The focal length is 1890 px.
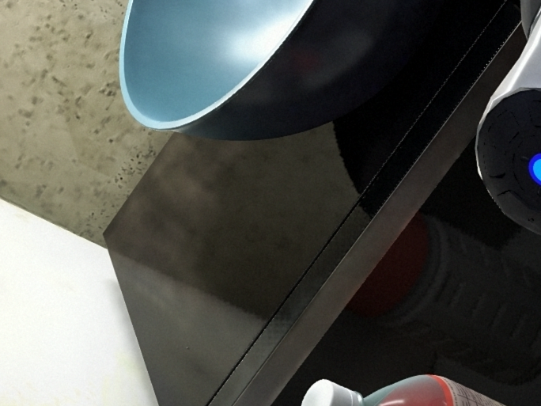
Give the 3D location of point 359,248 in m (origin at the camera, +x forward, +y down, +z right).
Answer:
(1.218, 0.029, 0.057)

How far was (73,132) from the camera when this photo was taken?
5.122 ft

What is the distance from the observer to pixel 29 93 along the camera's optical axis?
1.534 meters

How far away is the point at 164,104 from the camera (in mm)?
1299

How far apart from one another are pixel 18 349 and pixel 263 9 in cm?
30.3

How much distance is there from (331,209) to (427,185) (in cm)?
8.3

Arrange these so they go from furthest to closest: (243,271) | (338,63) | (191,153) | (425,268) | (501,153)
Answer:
(191,153) → (243,271) → (425,268) → (338,63) → (501,153)

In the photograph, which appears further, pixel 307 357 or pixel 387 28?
pixel 307 357

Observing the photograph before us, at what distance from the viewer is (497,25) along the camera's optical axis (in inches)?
46.58

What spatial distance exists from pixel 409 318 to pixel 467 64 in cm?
17.6

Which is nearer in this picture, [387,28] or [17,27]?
[387,28]

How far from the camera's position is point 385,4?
1.149m

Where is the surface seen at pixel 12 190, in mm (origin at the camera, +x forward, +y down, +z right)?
(1574, -11, -215)

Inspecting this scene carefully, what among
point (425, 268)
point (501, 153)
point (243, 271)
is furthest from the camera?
point (243, 271)

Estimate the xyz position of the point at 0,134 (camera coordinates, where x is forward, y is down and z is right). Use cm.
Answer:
(154.6, -5.5, -22.0)

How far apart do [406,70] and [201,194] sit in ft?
0.780

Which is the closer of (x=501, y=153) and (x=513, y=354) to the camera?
(x=501, y=153)

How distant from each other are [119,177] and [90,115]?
66 millimetres

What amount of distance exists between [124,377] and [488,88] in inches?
16.18

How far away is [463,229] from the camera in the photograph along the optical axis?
122.4 centimetres

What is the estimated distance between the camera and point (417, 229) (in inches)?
47.84

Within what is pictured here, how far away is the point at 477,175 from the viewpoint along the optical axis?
120.6 centimetres

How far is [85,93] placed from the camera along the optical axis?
154.6cm
